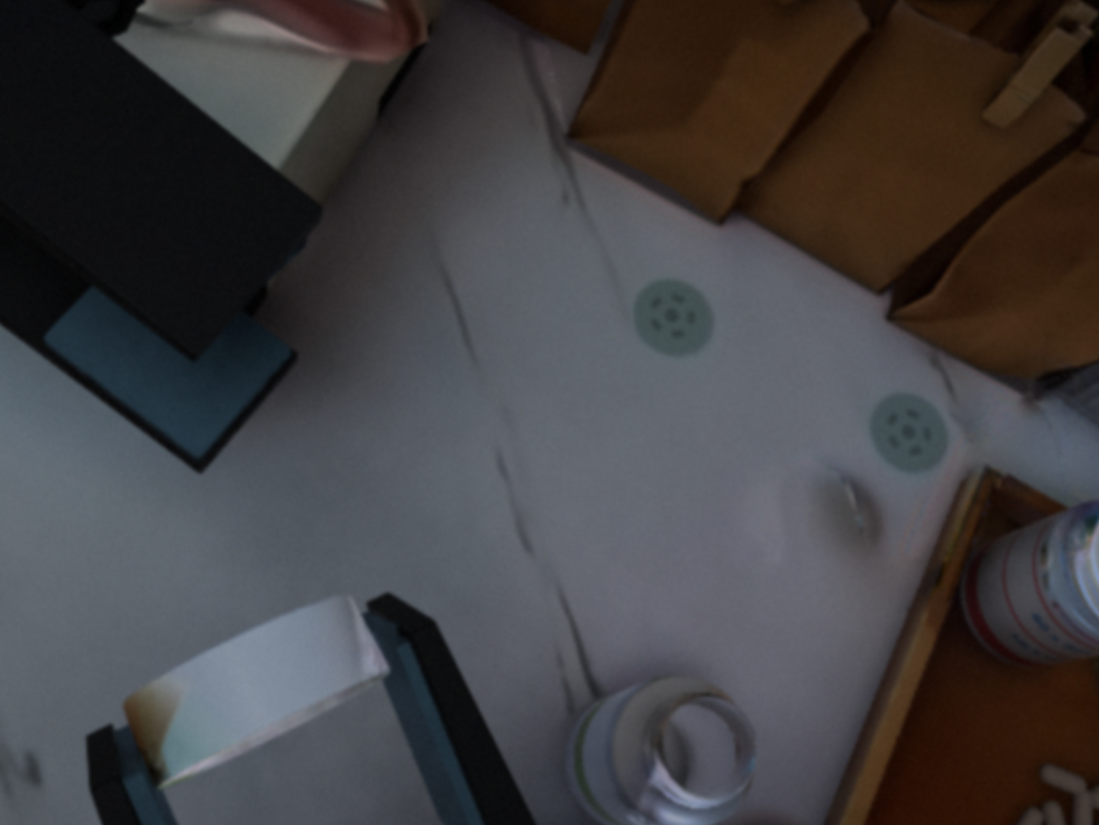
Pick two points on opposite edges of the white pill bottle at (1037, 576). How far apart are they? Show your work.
Physical size ≈ 5.2 cm
Edge pixels: (1023, 527), (1063, 663)
Size in pixels = sqrt((1063 - 1023)^2 + (663 - 527)^2) = 142 px
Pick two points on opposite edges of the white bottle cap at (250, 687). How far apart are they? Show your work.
Physical size ≈ 3.7 cm
Edge pixels: (138, 744), (369, 628)
Size in pixels = sqrt((369 - 138)^2 + (744 - 628)^2) = 258 px
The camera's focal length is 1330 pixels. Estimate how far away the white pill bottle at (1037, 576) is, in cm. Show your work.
Depth = focal length * physical size / size in pixels = 1330 * 5.2 / 142 = 48.7 cm
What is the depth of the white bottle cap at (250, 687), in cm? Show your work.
Depth = focal length * physical size / size in pixels = 1330 * 3.7 / 258 = 19.1 cm
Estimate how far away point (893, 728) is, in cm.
49.7
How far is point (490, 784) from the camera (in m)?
0.20
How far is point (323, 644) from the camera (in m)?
0.19
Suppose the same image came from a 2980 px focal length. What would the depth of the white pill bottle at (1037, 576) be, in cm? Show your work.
Depth = focal length * physical size / size in pixels = 2980 * 5.2 / 142 = 109.1 cm
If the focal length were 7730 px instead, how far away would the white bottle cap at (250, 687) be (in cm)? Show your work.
Depth = focal length * physical size / size in pixels = 7730 * 3.7 / 258 = 110.9 cm
